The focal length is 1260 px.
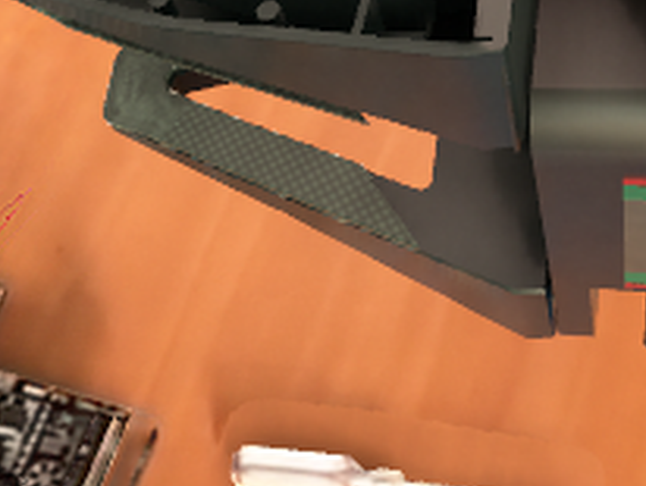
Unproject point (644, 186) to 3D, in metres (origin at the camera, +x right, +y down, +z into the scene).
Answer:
(0.036, -0.006, 0.145)

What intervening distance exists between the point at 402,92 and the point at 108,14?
0.044 meters

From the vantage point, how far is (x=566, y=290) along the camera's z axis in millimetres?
179

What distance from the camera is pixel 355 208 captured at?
0.626ft

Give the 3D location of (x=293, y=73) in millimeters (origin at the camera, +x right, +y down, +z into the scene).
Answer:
(-4, -20, 150)

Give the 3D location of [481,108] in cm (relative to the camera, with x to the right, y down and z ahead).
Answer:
(1.7, -1.4, 13.5)

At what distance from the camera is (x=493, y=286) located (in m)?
0.186

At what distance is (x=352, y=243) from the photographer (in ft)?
0.659

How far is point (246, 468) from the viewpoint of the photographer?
1.090 ft

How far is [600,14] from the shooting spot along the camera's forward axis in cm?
14.1

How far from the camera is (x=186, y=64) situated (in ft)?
0.536

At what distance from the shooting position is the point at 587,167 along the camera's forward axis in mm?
144

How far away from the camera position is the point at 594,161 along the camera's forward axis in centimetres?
14.2
